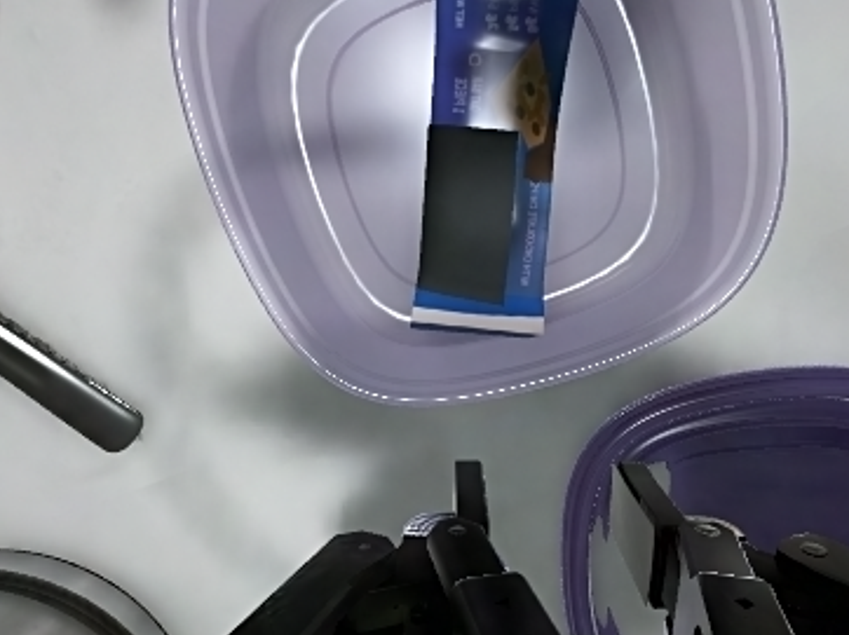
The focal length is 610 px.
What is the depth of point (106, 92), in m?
0.224
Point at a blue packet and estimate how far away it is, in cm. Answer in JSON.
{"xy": [498, 73], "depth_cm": 20.4}
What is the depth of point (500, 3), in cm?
19.7
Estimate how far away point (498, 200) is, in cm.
21.1
